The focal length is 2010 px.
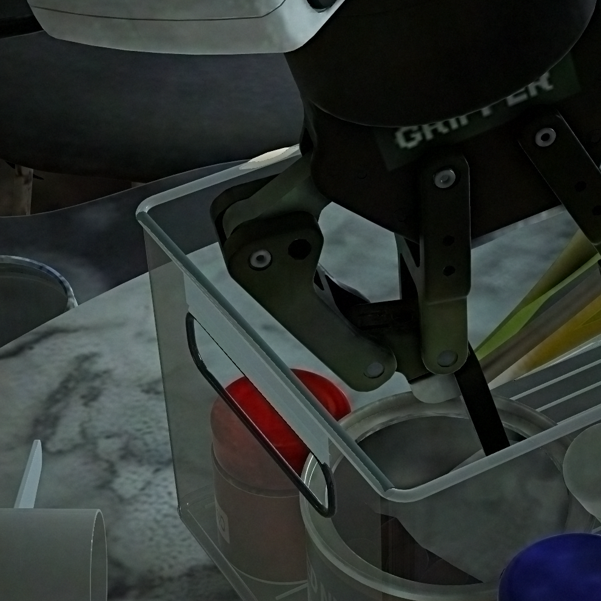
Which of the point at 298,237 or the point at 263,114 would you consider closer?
the point at 298,237

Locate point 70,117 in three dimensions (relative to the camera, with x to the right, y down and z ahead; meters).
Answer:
(-0.160, -0.127, 1.392)

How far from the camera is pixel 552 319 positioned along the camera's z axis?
2.079 feet

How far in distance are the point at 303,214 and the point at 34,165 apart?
92.5 cm

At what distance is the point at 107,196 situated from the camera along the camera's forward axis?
1314mm

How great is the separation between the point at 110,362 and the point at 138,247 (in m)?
0.542

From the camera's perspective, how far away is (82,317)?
759mm

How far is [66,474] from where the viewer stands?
692 mm

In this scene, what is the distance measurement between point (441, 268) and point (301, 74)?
64 mm

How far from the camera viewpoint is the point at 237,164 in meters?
1.314

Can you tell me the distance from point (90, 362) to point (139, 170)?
2.116ft

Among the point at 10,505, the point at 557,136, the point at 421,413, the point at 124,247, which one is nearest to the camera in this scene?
the point at 557,136

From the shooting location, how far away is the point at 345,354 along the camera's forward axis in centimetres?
50.1

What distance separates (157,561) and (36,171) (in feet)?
4.957

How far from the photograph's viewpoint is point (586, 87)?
0.474 meters

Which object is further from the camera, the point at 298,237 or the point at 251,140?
the point at 251,140

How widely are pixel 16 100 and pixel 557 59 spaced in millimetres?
995

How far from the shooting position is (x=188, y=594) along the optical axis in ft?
2.122

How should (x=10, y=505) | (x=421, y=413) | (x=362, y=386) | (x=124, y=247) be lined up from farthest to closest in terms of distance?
(x=124, y=247) → (x=10, y=505) → (x=421, y=413) → (x=362, y=386)

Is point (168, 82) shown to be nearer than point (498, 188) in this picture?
No

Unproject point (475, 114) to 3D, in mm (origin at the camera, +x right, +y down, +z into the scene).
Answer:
(41, -44, 471)

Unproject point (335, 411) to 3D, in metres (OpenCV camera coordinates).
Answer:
(0.011, 0.034, 0.623)

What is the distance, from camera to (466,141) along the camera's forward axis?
1.559 feet
